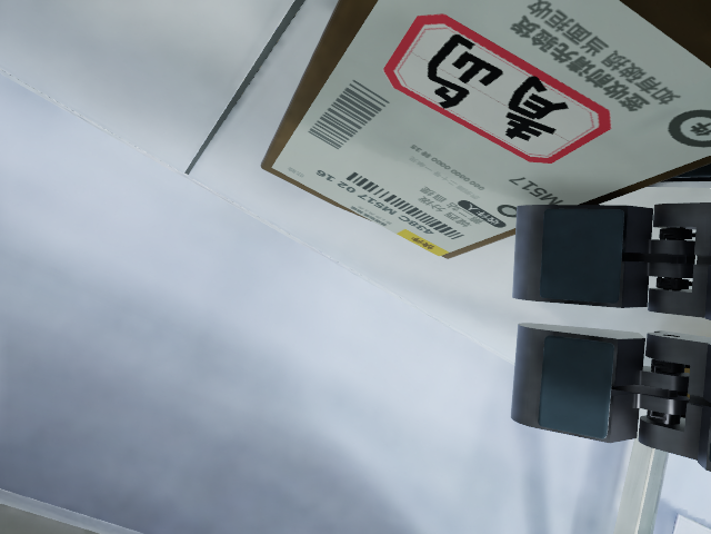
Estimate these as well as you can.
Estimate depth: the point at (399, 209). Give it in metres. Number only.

0.189

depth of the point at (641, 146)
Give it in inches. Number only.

4.5

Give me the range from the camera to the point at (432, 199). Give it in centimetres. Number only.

17.3

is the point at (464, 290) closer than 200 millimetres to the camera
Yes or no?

no

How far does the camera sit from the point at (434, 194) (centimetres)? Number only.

16.9

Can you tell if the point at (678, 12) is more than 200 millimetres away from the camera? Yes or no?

no

